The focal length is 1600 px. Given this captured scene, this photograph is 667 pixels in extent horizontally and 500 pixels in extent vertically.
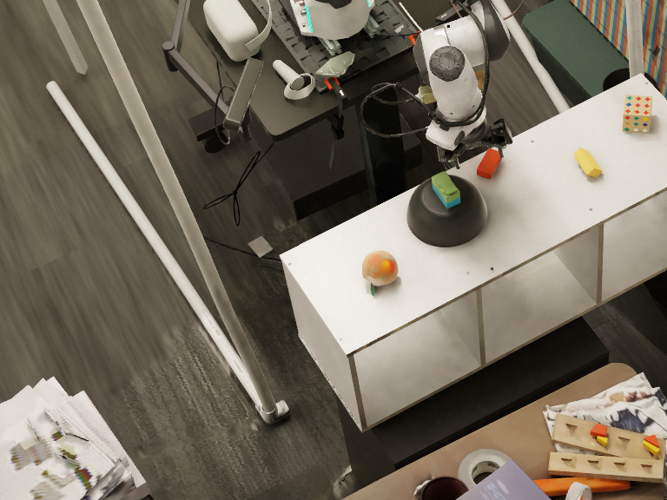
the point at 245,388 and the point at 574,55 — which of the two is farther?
the point at 574,55

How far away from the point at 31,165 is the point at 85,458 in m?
1.617

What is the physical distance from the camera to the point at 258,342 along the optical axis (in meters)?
4.256

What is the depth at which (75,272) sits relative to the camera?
4466 mm

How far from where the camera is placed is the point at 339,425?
407.6 cm

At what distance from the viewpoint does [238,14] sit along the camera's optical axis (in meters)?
3.648

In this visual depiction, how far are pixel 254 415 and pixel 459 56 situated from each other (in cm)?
145.8

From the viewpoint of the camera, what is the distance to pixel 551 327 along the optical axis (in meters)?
3.534

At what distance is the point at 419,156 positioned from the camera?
4379mm

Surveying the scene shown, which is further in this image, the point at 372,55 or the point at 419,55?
the point at 372,55

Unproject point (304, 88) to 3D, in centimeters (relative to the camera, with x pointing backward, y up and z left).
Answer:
(-356.0, 35.9, 6.5)

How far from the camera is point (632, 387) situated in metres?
3.157

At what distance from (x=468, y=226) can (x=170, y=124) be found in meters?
1.671

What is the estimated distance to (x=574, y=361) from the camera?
3492 mm

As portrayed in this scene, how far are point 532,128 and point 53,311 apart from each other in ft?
5.150

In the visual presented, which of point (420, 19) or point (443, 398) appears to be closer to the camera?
point (443, 398)

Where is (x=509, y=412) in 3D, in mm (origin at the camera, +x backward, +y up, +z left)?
(-3476, -354, -383)
